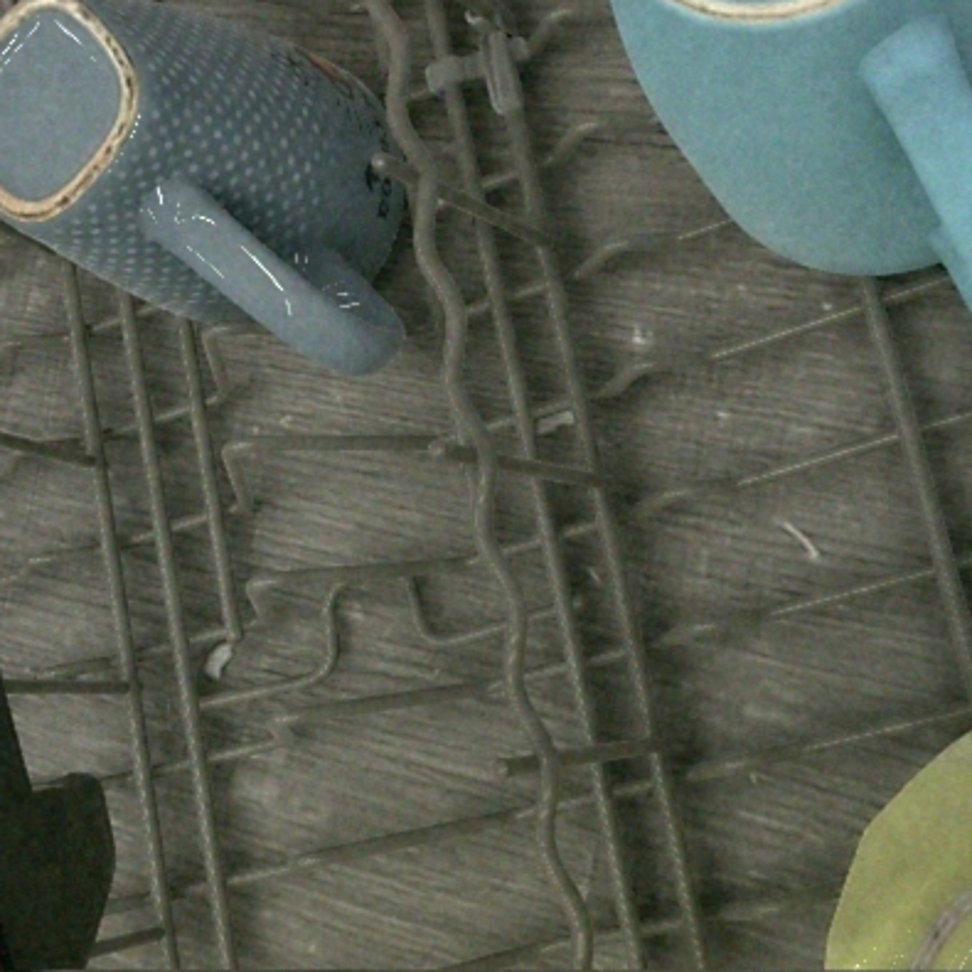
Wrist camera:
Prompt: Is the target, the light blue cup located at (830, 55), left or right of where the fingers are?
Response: Right

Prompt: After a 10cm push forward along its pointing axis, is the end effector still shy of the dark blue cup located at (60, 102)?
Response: Yep

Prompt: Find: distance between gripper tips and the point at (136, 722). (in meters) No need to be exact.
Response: Approx. 0.26m

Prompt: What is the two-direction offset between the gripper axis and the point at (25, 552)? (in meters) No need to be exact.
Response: Left: 0.15m, then down: 0.15m

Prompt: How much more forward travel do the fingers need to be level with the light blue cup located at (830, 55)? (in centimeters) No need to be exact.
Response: Approx. 13cm

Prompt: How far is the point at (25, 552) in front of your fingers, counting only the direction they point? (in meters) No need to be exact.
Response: Approx. 0.23m

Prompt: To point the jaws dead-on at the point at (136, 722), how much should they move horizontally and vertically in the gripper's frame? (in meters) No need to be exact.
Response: Left: 0.11m, then down: 0.16m

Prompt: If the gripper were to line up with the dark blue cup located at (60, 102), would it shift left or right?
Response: Left

